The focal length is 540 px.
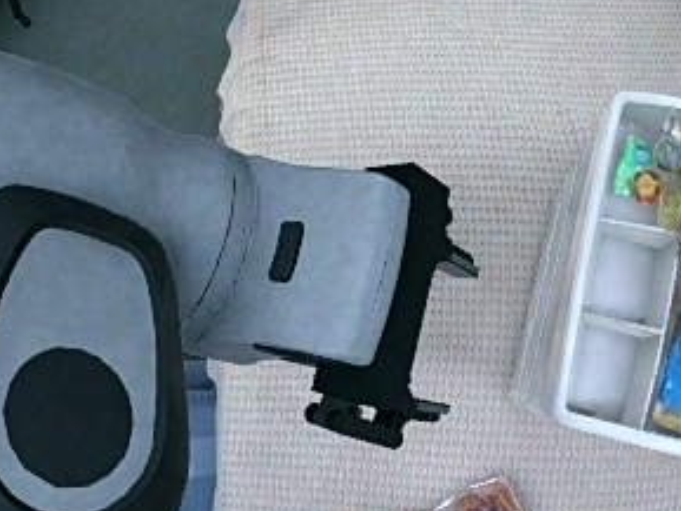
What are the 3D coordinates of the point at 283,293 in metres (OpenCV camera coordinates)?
(-0.019, 0.012, 0.178)

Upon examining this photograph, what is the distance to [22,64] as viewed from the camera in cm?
14.7

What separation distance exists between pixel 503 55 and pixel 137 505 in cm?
57.2

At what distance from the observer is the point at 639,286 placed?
11.75 inches

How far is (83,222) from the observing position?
0.129 m

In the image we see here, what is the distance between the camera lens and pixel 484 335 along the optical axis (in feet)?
1.620

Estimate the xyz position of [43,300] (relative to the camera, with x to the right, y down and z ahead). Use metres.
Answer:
(-0.069, 0.009, 0.112)

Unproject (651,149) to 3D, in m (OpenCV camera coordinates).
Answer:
(0.205, -0.076, 0.315)

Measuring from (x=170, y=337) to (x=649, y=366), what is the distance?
257 millimetres

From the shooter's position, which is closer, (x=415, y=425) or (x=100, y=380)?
(x=100, y=380)

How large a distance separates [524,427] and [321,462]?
0.654ft

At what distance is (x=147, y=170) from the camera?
6.55 inches

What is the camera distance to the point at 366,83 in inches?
22.82

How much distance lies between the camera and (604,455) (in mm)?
443

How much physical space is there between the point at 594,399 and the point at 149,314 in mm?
265

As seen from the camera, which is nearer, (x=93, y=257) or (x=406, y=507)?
(x=93, y=257)

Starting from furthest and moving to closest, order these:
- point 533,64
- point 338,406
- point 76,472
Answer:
point 533,64
point 338,406
point 76,472

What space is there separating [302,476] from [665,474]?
1.189ft

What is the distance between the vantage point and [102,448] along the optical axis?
11.1 cm

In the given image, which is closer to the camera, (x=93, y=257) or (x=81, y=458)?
(x=81, y=458)

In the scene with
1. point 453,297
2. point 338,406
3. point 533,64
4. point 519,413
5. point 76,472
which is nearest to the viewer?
point 76,472

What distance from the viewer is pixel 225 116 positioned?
61.3cm

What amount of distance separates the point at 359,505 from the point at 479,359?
0.184 metres
